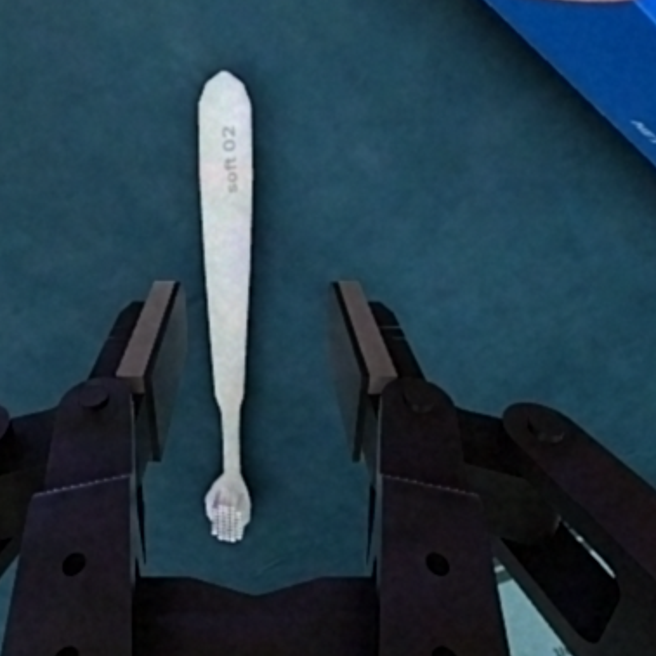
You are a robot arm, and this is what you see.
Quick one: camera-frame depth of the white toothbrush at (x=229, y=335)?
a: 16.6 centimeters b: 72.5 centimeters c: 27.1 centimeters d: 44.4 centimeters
a

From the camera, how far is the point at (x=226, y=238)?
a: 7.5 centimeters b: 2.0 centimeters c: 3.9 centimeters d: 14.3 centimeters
d

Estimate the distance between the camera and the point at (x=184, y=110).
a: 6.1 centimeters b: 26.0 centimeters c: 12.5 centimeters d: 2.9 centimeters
c

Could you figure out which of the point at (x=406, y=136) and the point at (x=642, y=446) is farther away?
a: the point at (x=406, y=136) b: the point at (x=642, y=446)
b

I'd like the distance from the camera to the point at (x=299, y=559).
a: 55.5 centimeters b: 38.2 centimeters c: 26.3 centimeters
c

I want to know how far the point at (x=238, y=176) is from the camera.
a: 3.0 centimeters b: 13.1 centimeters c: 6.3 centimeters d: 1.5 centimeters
b

